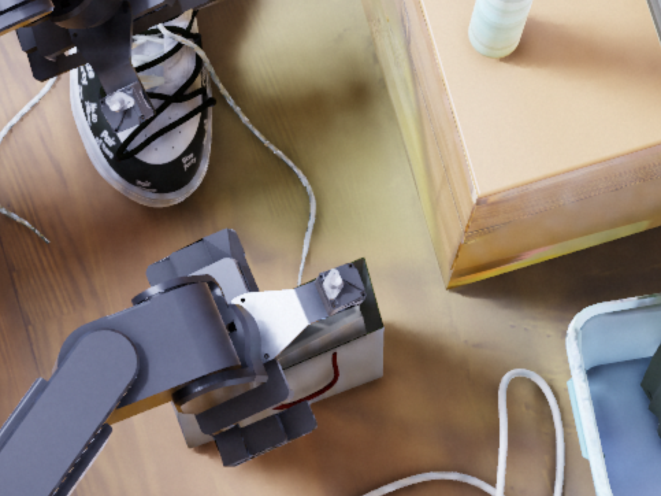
**Question:** Camera-to-light blue plastic container located at (657, 477) range?
**Answer:** 2.42 meters.

**Question:** Camera-to-surface at (193, 348) range?
**Answer:** 2.04 meters.

**Question:** Camera-to-surface at (634, 487) range?
**Answer:** 2.42 meters.

**Question:** Camera-to-surface at (178, 58) range?
**Answer:** 2.40 meters.

**Question:** Camera-to-surface at (635, 97) range?
**Answer:** 1.99 meters.

